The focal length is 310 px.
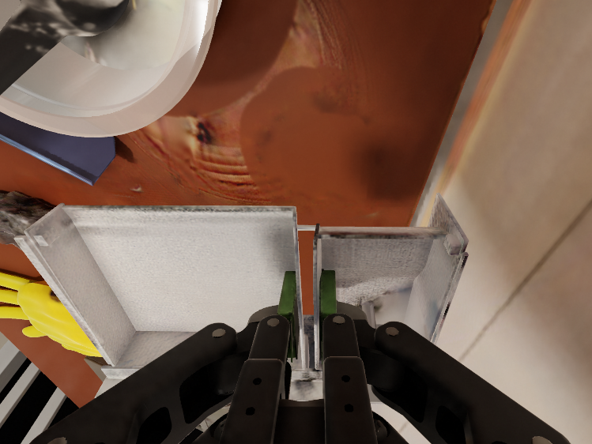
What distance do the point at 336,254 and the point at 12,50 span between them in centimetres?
16.4

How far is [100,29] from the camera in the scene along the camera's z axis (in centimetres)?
15.6

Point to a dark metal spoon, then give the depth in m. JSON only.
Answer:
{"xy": [35, 13], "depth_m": 0.145}

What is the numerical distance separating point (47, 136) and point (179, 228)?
0.143 m

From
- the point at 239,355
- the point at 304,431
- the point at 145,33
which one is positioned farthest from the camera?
the point at 145,33

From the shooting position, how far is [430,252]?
14.2cm

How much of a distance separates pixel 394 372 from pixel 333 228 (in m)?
0.059

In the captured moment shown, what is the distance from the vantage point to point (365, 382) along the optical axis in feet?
0.280

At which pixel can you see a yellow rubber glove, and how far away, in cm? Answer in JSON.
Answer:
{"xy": [45, 314], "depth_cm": 36.7}

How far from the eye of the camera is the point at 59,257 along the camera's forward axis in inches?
5.70

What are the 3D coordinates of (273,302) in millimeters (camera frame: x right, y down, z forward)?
(-12, 45, 175)

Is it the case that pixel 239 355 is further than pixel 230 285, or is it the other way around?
pixel 230 285

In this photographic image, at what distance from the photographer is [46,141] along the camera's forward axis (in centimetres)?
21.9

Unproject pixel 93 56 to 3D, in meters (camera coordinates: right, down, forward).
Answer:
(-0.105, -0.086, 0.173)

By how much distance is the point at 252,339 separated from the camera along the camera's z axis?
4.62 inches

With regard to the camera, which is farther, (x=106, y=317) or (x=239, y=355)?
(x=106, y=317)

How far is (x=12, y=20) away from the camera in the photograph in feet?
0.463

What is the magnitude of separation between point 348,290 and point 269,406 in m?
0.103

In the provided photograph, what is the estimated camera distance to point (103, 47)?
0.556 ft
